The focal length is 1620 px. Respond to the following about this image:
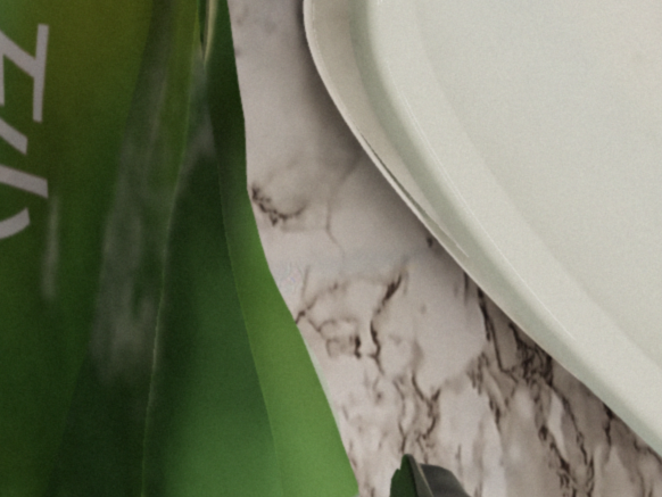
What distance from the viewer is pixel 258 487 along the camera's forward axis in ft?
0.55

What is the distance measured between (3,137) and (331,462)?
0.10m

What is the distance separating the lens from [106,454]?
0.712 ft

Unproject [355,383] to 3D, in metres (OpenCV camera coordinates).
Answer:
(0.008, 0.042, 0.509)

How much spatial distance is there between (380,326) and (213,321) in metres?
0.35

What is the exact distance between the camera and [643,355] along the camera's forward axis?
43.8cm

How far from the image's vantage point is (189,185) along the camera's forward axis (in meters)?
0.16

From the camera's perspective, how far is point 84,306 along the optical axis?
23.3 cm

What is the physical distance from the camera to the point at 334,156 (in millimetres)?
499

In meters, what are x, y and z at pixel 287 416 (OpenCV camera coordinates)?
(-0.005, 0.019, 0.183)

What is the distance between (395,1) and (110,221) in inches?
7.12

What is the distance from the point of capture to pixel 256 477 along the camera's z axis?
0.17 m

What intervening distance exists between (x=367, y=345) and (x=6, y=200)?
262mm

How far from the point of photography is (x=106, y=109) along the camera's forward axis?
0.23 meters

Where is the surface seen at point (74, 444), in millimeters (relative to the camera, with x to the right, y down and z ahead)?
(-36, 28, 226)

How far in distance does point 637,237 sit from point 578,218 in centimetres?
2.5

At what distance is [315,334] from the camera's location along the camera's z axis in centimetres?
50.1

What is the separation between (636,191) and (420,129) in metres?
0.17
